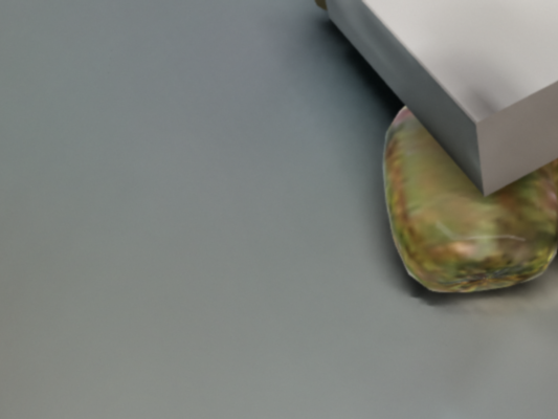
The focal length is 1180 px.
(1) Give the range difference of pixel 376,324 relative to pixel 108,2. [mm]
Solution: approx. -75 millimeters
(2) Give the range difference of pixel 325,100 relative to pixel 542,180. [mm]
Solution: approx. 50 millimeters
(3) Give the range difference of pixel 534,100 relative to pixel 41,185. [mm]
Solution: approx. -66 millimeters
